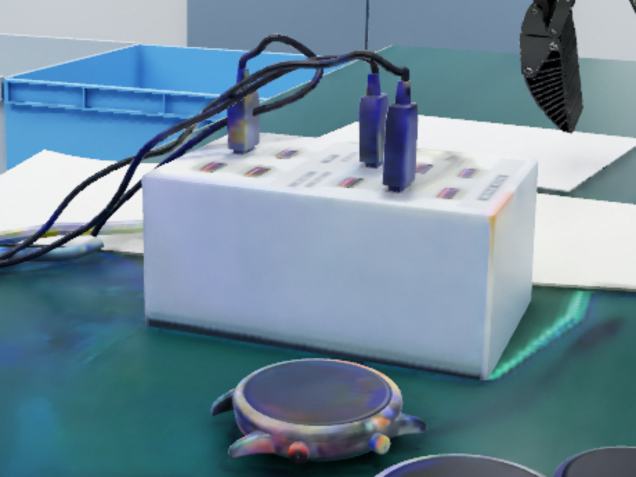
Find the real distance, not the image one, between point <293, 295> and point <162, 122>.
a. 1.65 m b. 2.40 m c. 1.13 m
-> c. 1.13 m
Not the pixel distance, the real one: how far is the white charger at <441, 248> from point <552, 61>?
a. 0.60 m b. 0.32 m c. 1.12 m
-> b. 0.32 m
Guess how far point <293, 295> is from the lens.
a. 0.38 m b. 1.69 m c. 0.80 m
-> a. 0.38 m
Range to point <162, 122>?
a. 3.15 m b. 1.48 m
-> b. 1.48 m
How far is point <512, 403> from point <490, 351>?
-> 0.02 m
